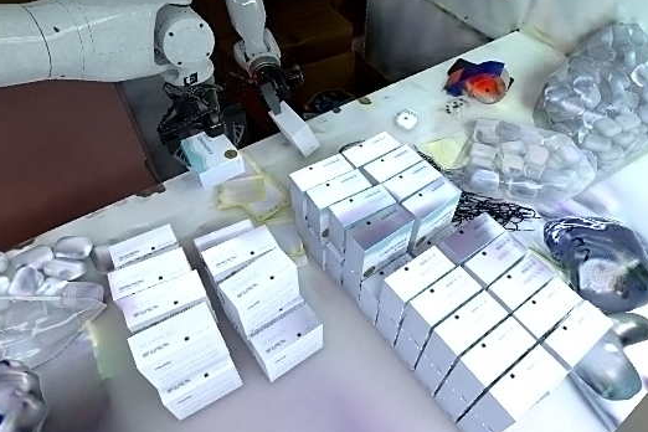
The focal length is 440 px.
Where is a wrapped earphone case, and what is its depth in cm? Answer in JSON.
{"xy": [86, 288], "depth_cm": 75.3}
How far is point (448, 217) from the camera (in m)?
0.794
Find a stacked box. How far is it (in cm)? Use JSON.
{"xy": [519, 391], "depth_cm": 55.2}
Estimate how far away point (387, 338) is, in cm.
75.5
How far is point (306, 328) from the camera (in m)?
0.676
